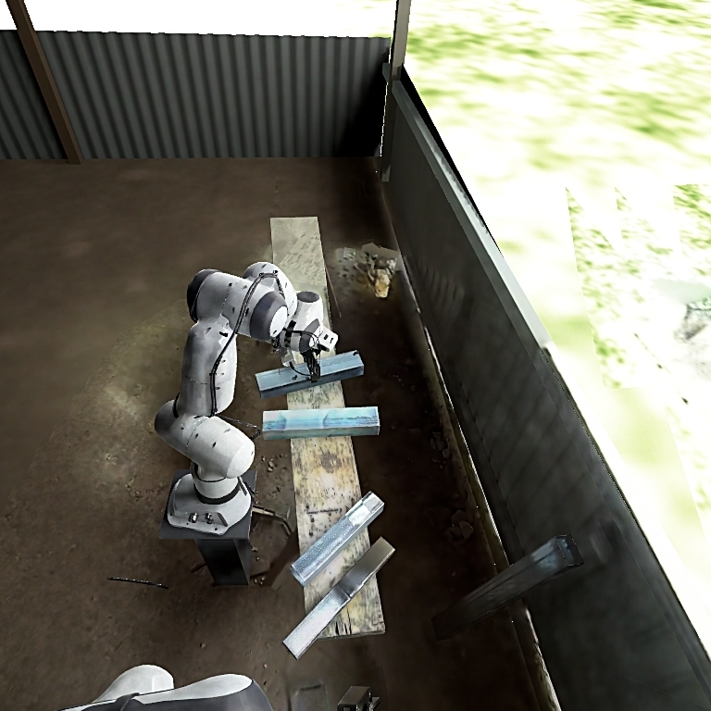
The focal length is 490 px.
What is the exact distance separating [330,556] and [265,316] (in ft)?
2.179

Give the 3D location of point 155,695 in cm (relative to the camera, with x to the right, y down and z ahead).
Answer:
(-21.0, 35.8, 51.7)

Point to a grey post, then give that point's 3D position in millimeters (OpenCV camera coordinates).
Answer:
(532, 566), at (446, 530, 1236)

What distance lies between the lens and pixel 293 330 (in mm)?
1360

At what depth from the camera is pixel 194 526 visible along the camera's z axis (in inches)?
51.86

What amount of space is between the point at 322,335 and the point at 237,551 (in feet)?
2.327

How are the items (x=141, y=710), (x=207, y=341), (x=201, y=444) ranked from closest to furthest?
(x=141, y=710) < (x=207, y=341) < (x=201, y=444)

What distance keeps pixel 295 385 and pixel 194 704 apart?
1169 mm

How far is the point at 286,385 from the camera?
161.5 centimetres

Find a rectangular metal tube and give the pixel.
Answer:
(307, 422)

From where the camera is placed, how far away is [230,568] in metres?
1.615

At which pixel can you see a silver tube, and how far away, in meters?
[351,579], 1.239 meters

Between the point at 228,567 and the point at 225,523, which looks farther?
the point at 228,567

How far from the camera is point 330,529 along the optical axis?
1297 mm

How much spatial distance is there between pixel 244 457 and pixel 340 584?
1.424 feet

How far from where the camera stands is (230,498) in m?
1.268

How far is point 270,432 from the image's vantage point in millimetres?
1497

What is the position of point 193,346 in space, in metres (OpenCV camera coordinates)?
(-0.316, -0.017, 0.955)

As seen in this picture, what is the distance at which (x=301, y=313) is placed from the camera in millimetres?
1387

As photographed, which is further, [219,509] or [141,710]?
[219,509]
